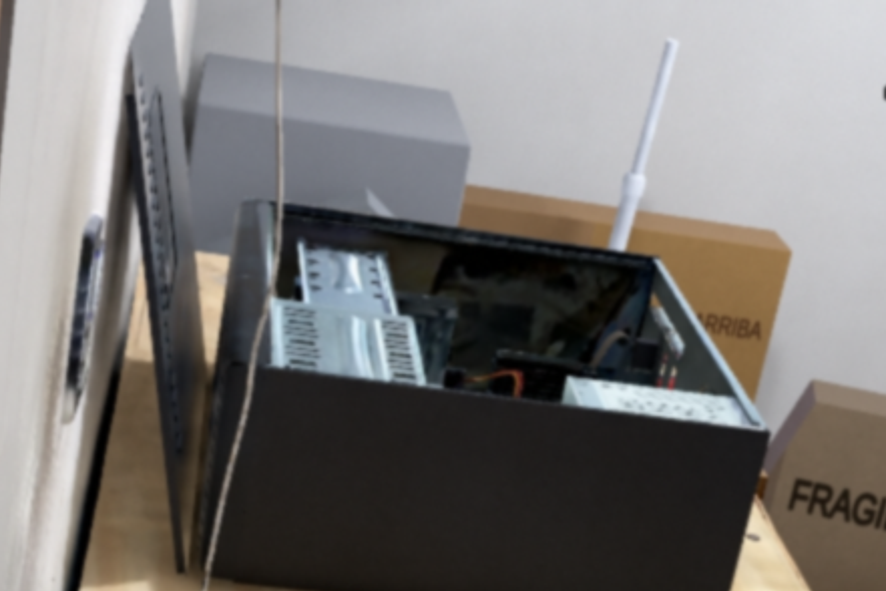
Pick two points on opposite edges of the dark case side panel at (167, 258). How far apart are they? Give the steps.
True size ≈ 39.8 cm
Edges: (144, 8), (192, 510)
Size in the image = sqrt((192 - 144)^2 + (510 - 8)^2) = 504 px
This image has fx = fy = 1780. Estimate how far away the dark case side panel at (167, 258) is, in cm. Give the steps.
Depth = focal length * true size / size in the image = 1780 * 39.8 / 504 = 140.6 cm
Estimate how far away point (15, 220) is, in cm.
63.3
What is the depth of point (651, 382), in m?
1.690
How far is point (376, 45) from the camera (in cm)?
353.4
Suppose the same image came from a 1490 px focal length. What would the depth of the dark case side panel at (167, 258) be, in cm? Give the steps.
Depth = focal length * true size / size in the image = 1490 * 39.8 / 504 = 117.7 cm
